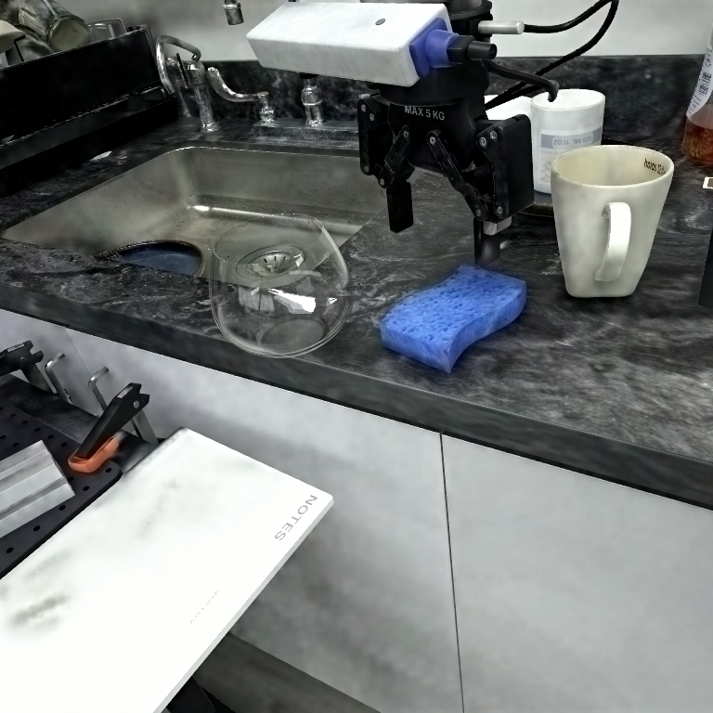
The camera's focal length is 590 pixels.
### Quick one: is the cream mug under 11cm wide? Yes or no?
Yes

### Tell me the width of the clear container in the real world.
11.4cm

